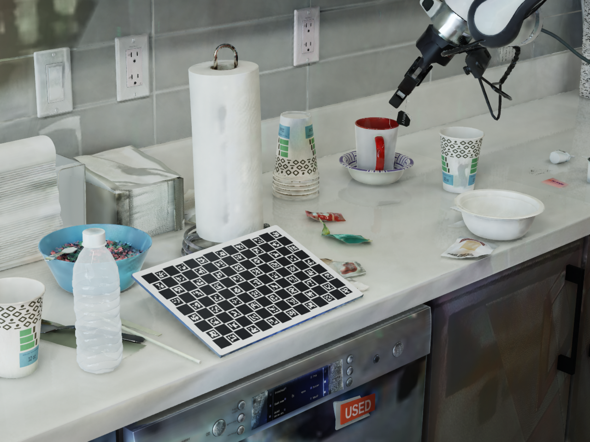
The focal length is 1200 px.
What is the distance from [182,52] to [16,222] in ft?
1.65

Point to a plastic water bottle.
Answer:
(97,350)

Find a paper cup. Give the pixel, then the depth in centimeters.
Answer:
[467,144], 229.3 centimeters

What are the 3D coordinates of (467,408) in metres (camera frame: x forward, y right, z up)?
(2.128, 0.306, -0.333)

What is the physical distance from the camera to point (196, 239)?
2059 millimetres

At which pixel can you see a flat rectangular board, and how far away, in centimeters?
(251,309), 174.1 centimeters

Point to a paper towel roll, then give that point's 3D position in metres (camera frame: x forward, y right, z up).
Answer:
(230,103), at (1.872, -0.101, 0.183)

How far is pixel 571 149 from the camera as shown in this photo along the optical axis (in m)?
2.64

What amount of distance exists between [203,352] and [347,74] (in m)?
1.06

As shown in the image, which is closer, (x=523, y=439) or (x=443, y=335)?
(x=443, y=335)

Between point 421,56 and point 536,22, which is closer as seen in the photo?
point 536,22

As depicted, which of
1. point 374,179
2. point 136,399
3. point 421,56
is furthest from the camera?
point 421,56

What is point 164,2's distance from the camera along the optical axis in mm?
2169

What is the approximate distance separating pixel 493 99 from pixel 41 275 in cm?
141.1

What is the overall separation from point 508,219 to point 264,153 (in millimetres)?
585

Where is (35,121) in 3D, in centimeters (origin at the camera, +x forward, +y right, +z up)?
(204.1, -44.2, 16.9)

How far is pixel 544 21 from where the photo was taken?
3.03m

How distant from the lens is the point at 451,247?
2.04 meters

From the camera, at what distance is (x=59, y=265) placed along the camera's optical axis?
179.7 cm

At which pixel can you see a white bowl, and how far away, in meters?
(491, 220), 2.057 meters

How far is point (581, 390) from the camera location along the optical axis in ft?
7.88

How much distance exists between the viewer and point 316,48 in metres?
2.46

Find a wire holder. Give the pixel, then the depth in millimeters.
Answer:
[191,240], 1978 millimeters
